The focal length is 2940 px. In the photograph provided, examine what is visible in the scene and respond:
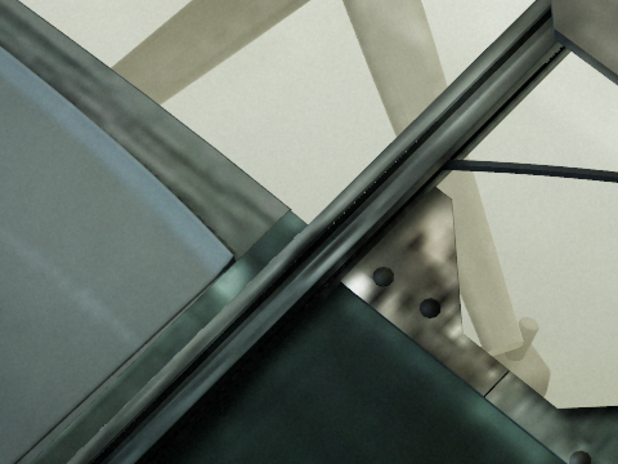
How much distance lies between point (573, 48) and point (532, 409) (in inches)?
5.89

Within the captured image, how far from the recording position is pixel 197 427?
112.7cm

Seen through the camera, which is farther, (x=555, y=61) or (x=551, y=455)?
(x=555, y=61)

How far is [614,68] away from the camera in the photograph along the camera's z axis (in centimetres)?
115.7

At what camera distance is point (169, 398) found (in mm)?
1118

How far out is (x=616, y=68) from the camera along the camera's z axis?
1.16 meters

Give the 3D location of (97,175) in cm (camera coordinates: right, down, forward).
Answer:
(-8.5, -2.2, 117.9)

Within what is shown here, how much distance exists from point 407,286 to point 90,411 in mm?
132

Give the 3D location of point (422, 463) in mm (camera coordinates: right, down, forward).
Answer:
(43, 88, 1114)

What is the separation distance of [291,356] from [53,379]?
93mm

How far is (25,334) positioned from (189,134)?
10.8 centimetres

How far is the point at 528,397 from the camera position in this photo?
1121 millimetres

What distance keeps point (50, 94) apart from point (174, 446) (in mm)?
166

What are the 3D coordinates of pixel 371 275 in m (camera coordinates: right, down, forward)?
(0.024, 0.017, 1.149)

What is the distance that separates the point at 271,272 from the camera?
1.13m

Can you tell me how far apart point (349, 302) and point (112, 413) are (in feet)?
0.34

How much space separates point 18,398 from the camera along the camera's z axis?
1.14 meters

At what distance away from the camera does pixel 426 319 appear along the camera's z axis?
1139 millimetres

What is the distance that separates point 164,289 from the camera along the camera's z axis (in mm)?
1154
